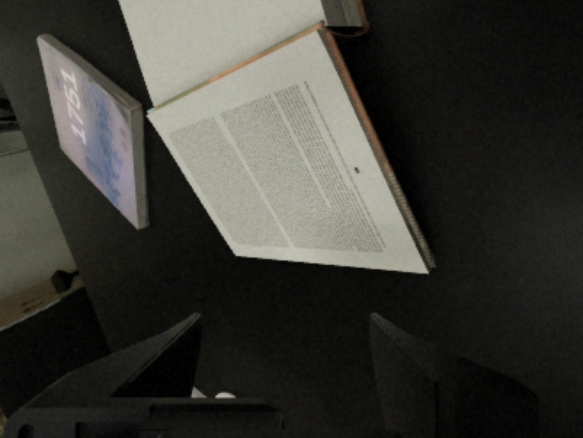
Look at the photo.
Camera distance of the surface at (420,25)?
A) 104.7 cm
B) 23.6 cm
C) 49.7 cm
D) 220.8 cm
B)
Camera distance of the surface at (83,34)?
A) 92.8 cm
B) 258.9 cm
C) 155.0 cm
D) 55.6 cm
D)
Camera distance of the surface at (290,386)?
A) 73.5 cm
B) 52.2 cm
B)
Camera distance of the surface at (304,102)?
A) 27.0 cm
B) 50.9 cm
A)
Camera distance of the surface at (573,28)?
A) 57.6 cm
B) 18.8 cm
C) 39.7 cm
D) 27.3 cm
B)
Camera distance of the surface at (87,264)?
A) 203.3 cm
B) 100.7 cm
B)
If you measured straight from the surface at (83,34) to the surface at (290,386) with a ruler, what would you get?
A) 31.0 cm
B) 53.8 cm
C) 17.9 cm
B)
Say the depth of the surface at (252,412).
A) 4.9 cm
B) 9.7 cm
B)
